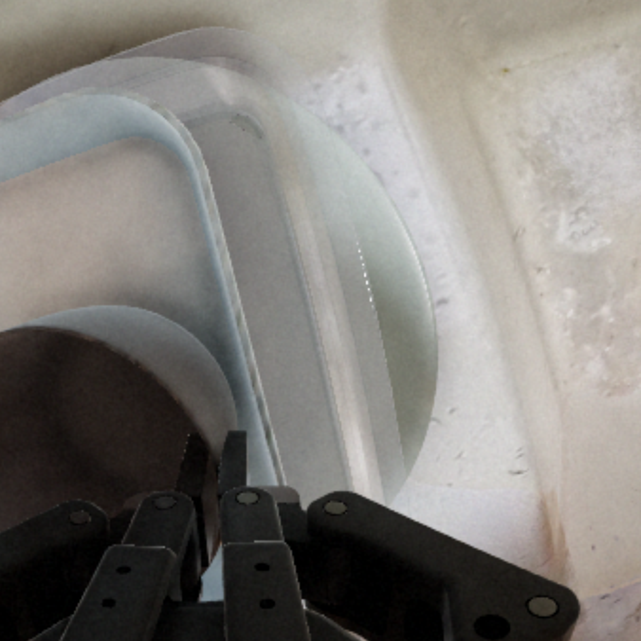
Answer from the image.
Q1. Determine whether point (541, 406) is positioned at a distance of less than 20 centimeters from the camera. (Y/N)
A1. N

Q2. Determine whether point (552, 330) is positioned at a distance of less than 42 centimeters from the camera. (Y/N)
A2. Y

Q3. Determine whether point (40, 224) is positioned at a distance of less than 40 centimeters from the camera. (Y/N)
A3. Y

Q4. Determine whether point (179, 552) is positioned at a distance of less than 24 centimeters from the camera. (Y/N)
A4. Y

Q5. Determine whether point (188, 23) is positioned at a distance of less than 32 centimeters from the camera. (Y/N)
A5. Y

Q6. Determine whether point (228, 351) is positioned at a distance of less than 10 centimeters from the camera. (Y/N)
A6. N

